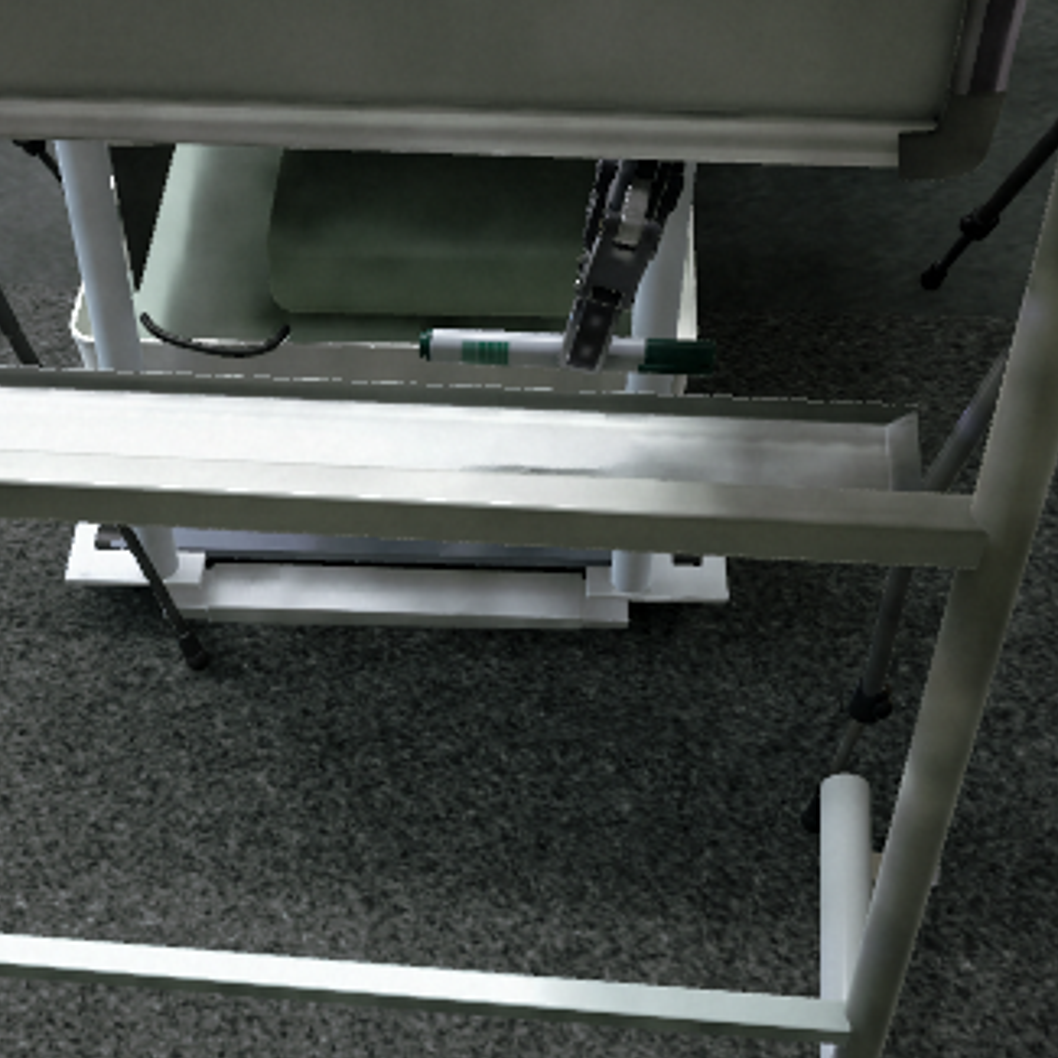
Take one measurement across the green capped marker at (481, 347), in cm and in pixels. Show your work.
Real size ≈ 6.8 cm
Endpoints: (420, 345), (559, 351)
Size in pixels = sqrt((559 - 420)^2 + (351 - 345)^2) = 139 px
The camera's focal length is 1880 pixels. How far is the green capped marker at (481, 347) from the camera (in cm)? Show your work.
Distance = focal length * real size / size in pixels = 1880 * 6.8 / 139 = 92.0 cm
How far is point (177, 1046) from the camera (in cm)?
147.7
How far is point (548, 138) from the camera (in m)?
0.76
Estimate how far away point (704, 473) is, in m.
0.94
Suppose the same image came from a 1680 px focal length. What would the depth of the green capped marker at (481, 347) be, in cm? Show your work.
Distance = focal length * real size / size in pixels = 1680 * 6.8 / 139 = 82.2 cm
